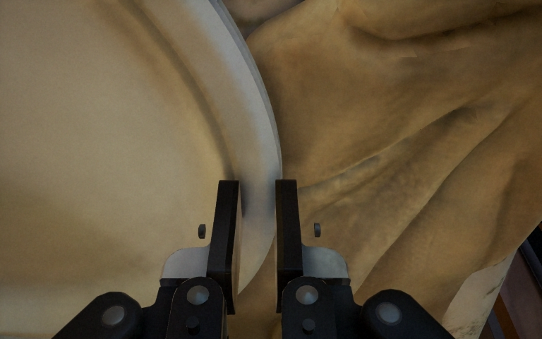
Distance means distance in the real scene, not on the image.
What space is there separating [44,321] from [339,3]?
0.700 ft

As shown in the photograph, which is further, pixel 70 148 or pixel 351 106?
pixel 70 148

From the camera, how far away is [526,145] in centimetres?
16.8

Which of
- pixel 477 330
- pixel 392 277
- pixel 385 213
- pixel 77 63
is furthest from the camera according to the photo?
pixel 477 330

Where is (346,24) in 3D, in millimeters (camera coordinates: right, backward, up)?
(21, -117, 40)

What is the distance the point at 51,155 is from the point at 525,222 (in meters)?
0.203

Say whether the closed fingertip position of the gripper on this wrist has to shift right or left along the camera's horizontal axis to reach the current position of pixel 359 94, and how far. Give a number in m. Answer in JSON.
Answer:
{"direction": "right", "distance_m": 0.032}

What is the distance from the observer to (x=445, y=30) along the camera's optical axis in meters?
0.130

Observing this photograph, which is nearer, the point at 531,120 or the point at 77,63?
the point at 77,63

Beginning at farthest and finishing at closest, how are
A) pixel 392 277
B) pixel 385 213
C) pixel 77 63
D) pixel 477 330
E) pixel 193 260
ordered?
pixel 477 330, pixel 392 277, pixel 385 213, pixel 77 63, pixel 193 260

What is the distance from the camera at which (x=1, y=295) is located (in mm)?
223

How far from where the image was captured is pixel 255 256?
164 mm

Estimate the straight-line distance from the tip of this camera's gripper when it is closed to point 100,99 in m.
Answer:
0.063

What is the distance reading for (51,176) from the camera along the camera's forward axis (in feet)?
0.551

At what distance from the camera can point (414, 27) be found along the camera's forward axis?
0.390 ft

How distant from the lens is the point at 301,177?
158 mm

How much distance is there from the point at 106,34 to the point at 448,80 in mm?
105

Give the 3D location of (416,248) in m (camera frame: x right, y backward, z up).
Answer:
(0.072, -0.209, -0.039)

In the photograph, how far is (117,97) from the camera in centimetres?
14.2

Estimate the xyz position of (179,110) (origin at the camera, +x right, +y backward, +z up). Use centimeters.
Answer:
(-3.1, -14.2, 2.0)

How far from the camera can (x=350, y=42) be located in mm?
121

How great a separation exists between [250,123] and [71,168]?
85 mm

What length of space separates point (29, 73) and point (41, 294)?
0.137 metres

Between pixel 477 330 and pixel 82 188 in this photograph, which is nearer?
pixel 82 188

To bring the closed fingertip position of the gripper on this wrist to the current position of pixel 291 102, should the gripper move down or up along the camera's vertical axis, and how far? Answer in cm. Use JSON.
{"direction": "up", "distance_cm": 3.2}

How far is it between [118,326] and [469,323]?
344mm

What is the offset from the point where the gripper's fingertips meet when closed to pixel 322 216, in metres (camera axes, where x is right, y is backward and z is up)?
(0.026, -0.041, -0.011)
